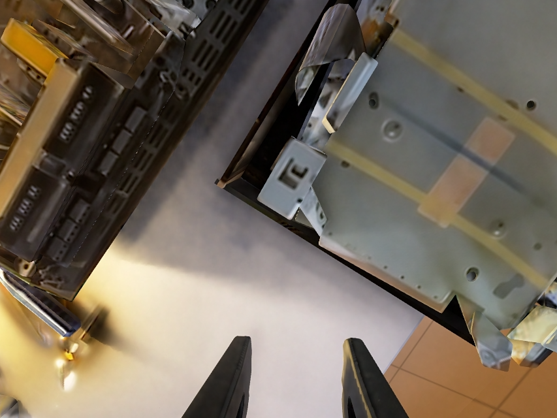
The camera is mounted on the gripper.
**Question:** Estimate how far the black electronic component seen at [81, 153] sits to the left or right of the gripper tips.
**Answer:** left: 9.7 cm

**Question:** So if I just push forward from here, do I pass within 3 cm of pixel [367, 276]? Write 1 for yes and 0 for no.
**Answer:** 0

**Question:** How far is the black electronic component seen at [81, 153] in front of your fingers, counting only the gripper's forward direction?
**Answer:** 6.4 cm

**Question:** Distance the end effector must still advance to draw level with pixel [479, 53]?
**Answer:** 8.3 cm

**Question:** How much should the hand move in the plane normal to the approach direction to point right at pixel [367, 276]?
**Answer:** right: 3.7 cm, down: 2.4 cm

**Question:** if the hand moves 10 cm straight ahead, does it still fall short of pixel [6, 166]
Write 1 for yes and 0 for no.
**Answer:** 0

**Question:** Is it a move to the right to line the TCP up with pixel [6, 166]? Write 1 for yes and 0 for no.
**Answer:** 0

